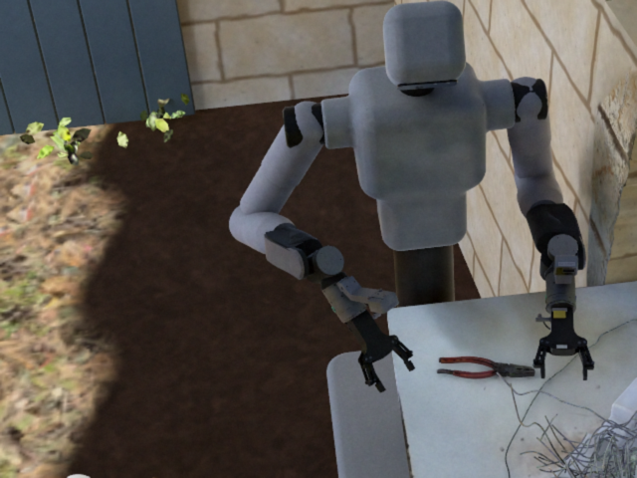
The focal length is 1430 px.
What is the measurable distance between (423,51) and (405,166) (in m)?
0.278

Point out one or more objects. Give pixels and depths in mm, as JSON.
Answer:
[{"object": "red handled pliers", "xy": [501, 367], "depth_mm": 2903}]

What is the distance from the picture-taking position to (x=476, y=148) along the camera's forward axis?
2.824 metres

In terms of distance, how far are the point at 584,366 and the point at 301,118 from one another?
2.400 feet

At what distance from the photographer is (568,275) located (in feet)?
8.830

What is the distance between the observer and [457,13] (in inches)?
104.71

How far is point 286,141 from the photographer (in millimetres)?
2843

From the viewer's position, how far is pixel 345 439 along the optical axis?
11.387ft

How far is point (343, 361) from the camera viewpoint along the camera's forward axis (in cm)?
366.9

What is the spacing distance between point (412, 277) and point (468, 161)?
1.168 feet

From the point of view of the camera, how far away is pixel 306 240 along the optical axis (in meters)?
2.814

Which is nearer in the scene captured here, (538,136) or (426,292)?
(538,136)

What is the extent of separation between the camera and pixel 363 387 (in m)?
3.595

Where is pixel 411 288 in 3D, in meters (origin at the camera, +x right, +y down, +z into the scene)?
(0.203, 0.107, 3.110)

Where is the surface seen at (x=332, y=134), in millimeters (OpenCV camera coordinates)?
(29, -205, 2819)

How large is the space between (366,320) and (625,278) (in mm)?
648

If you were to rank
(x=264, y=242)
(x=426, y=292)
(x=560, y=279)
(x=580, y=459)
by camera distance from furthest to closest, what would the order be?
(x=426, y=292) > (x=264, y=242) > (x=560, y=279) > (x=580, y=459)
